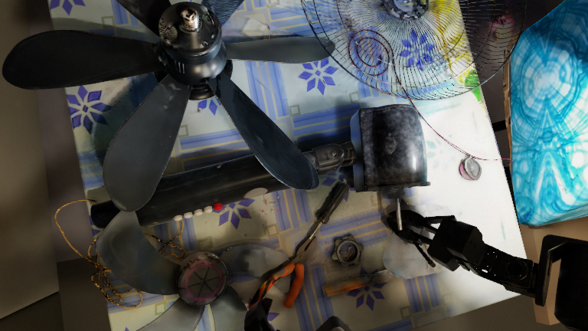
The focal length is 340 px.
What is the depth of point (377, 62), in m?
0.739
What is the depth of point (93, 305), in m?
1.296
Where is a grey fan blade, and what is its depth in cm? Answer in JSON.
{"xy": [201, 274], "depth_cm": 62.5}
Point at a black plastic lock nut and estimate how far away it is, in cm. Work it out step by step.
Position in the image: (343, 262)
Edge pixels: (335, 239), (359, 263)
Span in the image = sqrt((359 - 335)^2 + (263 - 239)^2) = 34 px
Real span: about 7.4 cm
Distance from the camera = focal length * real span / span in the image = 340 * 7.4 / 34 = 74.0 cm
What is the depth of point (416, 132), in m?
0.627
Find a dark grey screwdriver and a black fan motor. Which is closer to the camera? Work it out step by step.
Dark grey screwdriver: pixel (332, 204), depth: about 69.6 cm
Black fan motor: pixel (400, 156), depth: about 61.2 cm
Depths: 61.2 < 69.6
Closer: black fan motor
